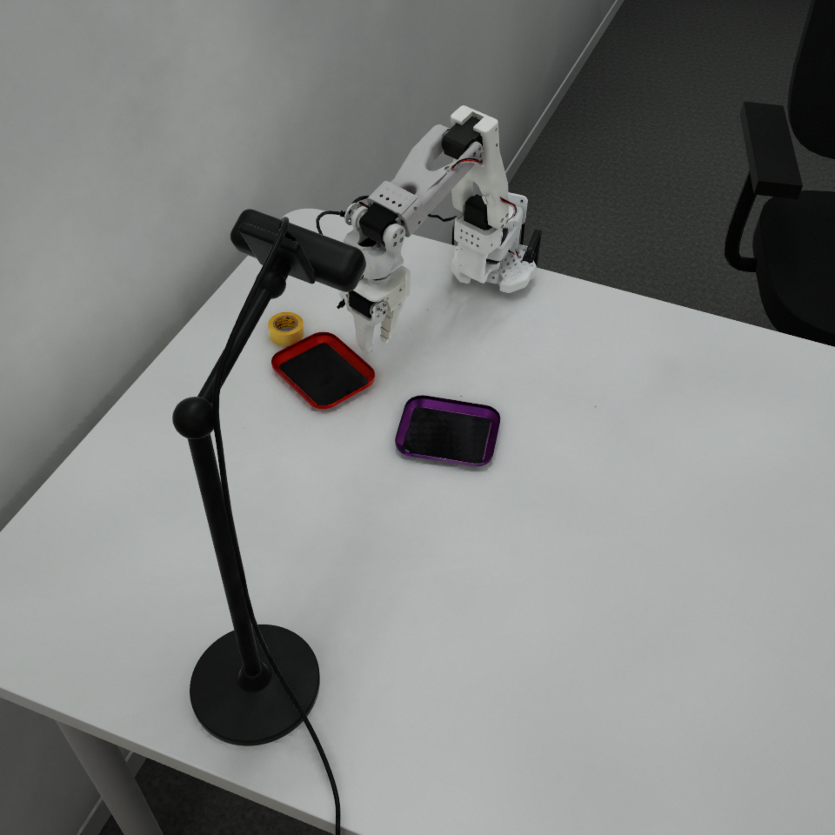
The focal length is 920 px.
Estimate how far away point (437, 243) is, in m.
1.252
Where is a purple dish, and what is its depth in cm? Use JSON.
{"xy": [421, 438], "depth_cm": 100.4}
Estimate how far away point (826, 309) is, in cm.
158.8
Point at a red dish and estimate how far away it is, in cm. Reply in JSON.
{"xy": [307, 359], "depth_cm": 107.9}
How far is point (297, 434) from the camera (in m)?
1.001
